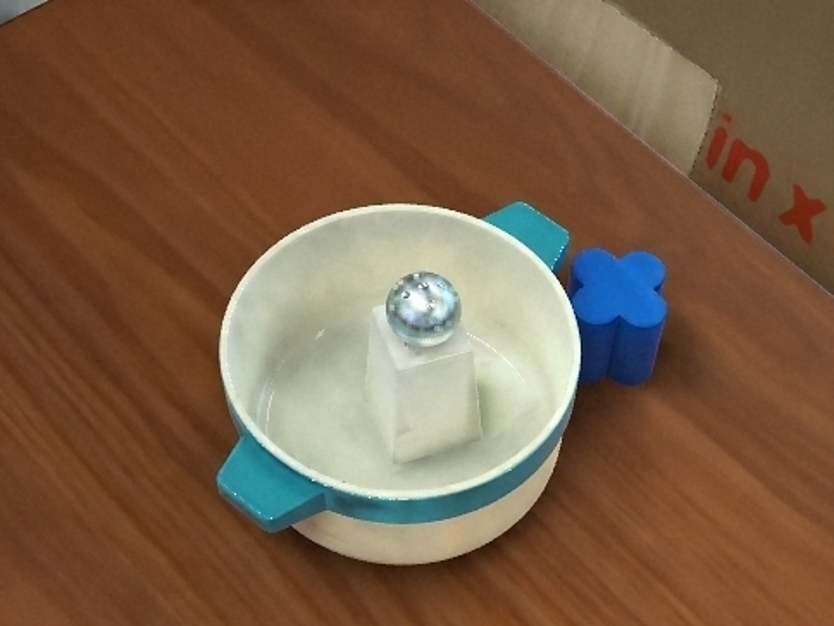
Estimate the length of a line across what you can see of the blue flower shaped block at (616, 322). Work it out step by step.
Physical span ≈ 4.8 cm
Edges: (616, 258), (616, 381)
Apparent span = 381 − 258 = 123 px
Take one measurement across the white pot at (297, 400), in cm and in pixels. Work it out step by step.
Physical span ≈ 13.4 cm
Edges: (398, 203), (398, 563)
Apparent span = 563 − 203 = 360 px
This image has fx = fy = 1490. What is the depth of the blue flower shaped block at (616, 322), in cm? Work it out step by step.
Depth = focal length × physical span / apparent span = 1490 × 4.8 / 123 = 58.1 cm
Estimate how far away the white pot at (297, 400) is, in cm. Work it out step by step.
Depth = focal length × physical span / apparent span = 1490 × 13.4 / 360 = 55.5 cm
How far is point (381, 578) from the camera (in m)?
0.539
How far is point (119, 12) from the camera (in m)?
0.669
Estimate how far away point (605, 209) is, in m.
0.636
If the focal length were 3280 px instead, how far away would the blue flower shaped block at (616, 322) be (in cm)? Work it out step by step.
Depth = focal length × physical span / apparent span = 3280 × 4.8 / 123 = 128.0 cm
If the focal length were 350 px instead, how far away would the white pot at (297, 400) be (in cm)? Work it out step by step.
Depth = focal length × physical span / apparent span = 350 × 13.4 / 360 = 13.0 cm
